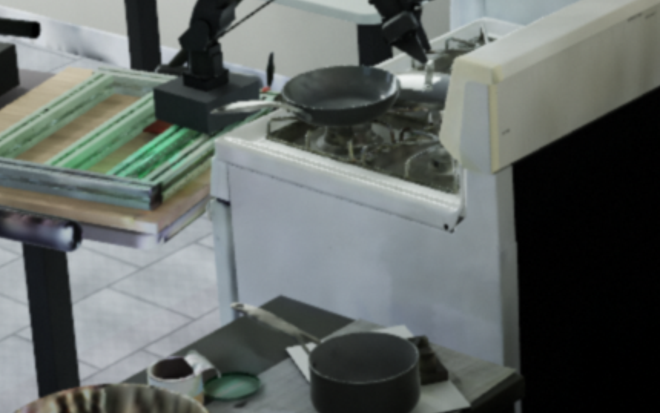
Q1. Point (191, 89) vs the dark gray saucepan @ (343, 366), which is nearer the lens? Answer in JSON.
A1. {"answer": "dark gray saucepan @ (343, 366)"}

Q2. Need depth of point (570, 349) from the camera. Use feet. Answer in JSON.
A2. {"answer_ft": 13.6}

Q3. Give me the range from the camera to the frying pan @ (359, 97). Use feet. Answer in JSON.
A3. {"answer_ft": 14.3}

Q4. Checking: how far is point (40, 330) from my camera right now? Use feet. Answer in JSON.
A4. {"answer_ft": 15.9}

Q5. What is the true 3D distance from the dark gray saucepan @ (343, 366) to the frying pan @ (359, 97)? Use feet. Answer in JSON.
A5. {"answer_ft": 2.4}

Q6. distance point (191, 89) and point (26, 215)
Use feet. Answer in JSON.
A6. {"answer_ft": 1.4}

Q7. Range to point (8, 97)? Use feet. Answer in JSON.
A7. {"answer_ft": 16.2}

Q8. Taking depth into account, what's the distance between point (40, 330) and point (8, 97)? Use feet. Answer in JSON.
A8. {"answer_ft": 1.6}

